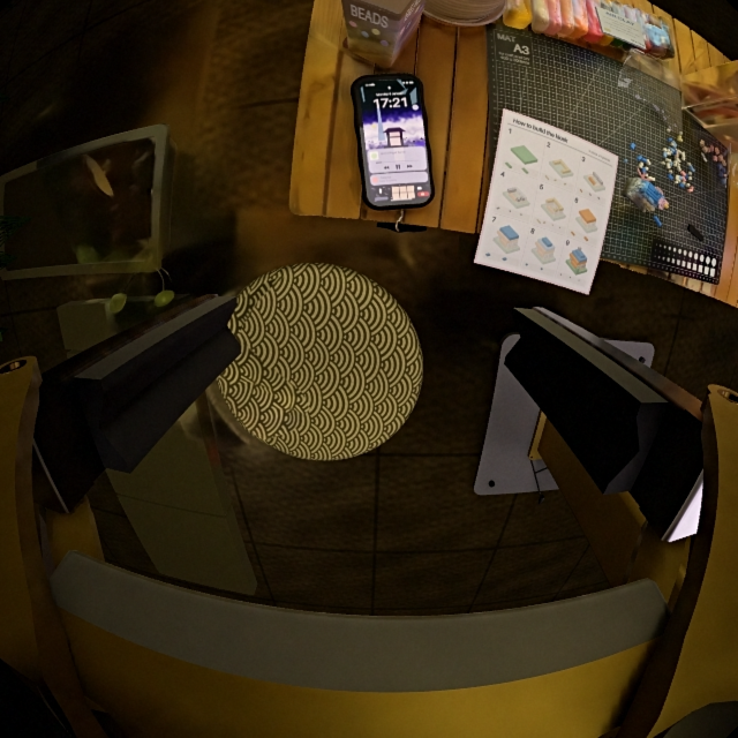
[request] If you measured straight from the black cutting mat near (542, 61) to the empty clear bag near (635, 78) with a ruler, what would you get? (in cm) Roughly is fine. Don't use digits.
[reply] fourteen centimetres
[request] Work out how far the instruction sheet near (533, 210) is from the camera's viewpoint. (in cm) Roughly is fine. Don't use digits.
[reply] thirty-six centimetres
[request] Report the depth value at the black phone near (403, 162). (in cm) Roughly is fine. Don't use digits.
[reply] thirty-four centimetres
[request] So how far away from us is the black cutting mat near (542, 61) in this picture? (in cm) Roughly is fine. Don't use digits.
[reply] twenty-eight centimetres
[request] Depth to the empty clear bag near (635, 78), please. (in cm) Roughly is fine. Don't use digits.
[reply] twenty-six centimetres
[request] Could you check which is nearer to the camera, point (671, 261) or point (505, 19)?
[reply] point (505, 19)
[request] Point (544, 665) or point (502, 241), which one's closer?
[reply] point (544, 665)
